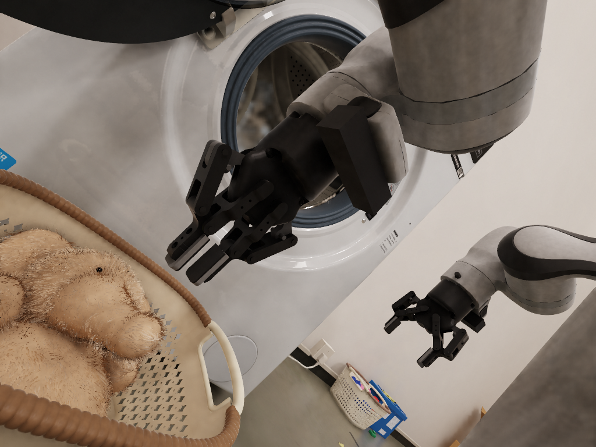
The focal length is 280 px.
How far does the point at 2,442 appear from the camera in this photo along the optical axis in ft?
0.448

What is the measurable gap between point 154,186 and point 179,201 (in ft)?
0.120

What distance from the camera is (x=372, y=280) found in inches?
52.71

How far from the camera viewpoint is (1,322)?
21.1 cm

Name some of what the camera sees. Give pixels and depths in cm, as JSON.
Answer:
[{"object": "basket", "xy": [358, 410], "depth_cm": 129.2}]

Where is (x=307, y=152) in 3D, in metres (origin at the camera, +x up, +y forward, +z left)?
(0.059, 0.237, -0.008)

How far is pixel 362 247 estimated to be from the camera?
56.8 centimetres

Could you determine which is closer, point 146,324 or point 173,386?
point 146,324

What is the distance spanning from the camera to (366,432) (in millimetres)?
1362

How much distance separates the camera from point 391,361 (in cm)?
161.5

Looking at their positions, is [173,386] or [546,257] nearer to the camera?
[173,386]

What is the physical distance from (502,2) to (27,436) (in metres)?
0.339

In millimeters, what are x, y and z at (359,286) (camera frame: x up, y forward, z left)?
(-292, 1317, -289)

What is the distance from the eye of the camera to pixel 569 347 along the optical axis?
0.241 feet

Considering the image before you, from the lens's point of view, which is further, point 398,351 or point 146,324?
point 398,351

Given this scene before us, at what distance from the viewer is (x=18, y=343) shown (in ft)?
0.695

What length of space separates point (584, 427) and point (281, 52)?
86.9cm

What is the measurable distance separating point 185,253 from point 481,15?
253 millimetres
